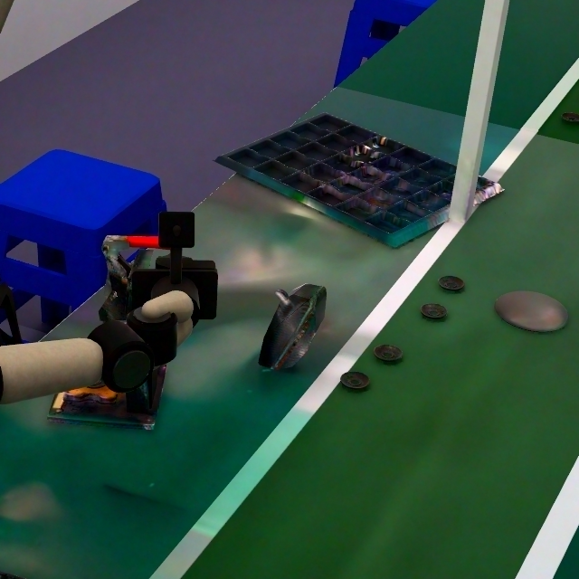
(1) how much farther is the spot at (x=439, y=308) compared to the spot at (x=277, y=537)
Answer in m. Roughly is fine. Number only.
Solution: 0.5
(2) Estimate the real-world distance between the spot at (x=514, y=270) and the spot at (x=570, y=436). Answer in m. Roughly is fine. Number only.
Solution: 0.4
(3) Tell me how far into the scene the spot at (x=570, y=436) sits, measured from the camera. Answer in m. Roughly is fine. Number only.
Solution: 1.9
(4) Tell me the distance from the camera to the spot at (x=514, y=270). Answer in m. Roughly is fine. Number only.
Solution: 2.3
